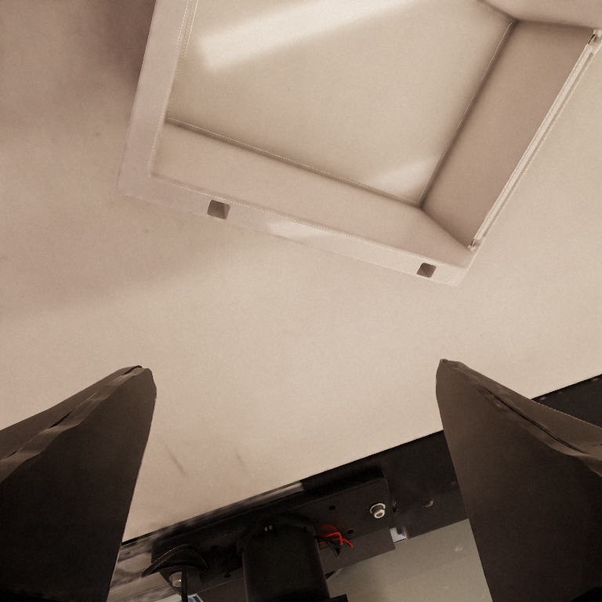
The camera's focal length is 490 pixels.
Compared with the jaws, point (x=390, y=17) is off to the right.
The left/right displacement of point (x=349, y=376) relative to the tool tip is 1.5in right.
Looking down the gripper's axis, the fingertips are behind point (x=282, y=254) by 4.7in.
The off-center distance of point (x=282, y=254) from the gripper centerline is 0.2in left.
